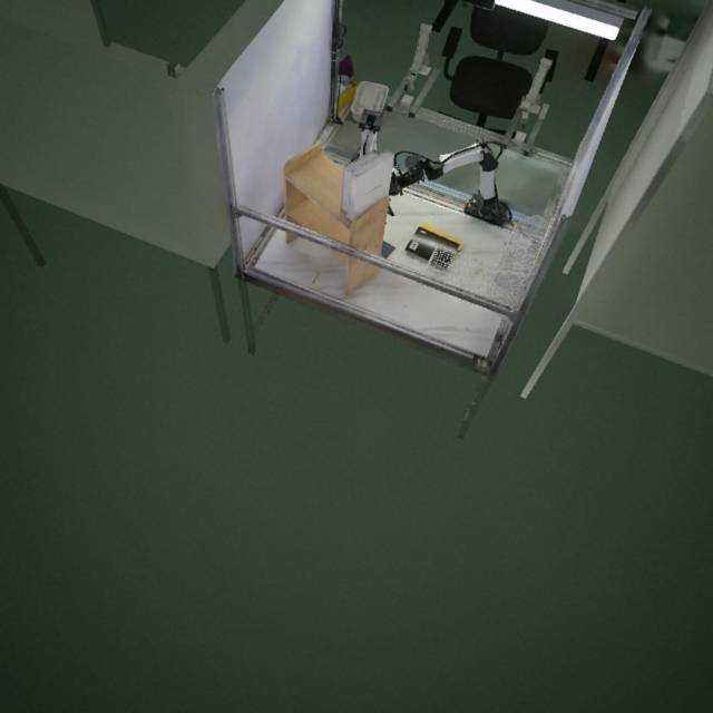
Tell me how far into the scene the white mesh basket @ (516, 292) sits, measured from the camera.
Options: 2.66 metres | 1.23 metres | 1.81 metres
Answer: 2.66 metres
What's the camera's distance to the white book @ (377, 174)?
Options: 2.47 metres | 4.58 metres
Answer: 2.47 metres
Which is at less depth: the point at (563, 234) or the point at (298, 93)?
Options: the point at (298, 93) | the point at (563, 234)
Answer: the point at (563, 234)
